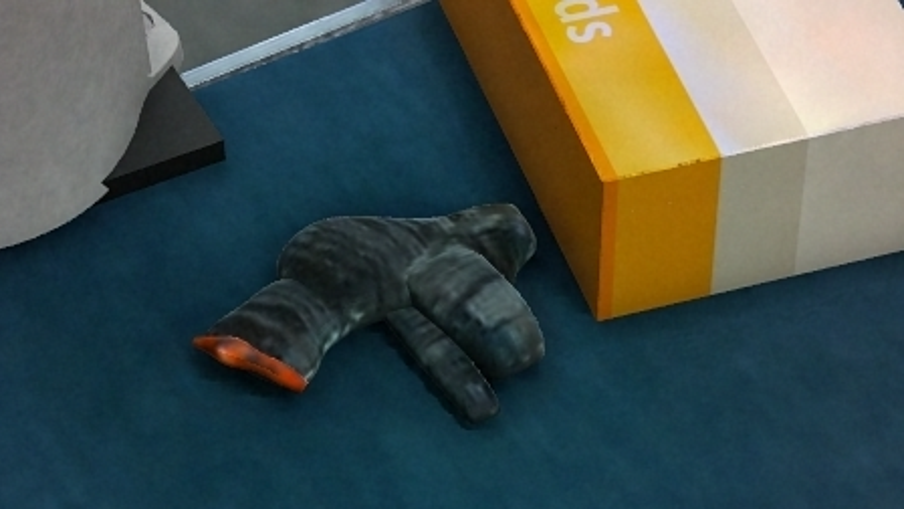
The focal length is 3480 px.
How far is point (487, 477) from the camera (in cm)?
120.0
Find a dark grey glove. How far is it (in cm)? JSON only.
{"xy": [360, 277], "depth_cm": 123.6}
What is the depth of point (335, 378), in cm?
123.3
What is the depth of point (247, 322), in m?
1.227
